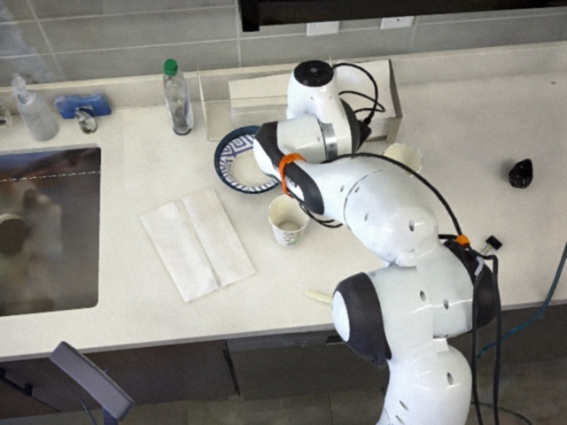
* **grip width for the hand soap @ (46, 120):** 0.06 m
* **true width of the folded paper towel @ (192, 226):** 0.17 m
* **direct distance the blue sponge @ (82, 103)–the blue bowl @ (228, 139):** 0.36 m
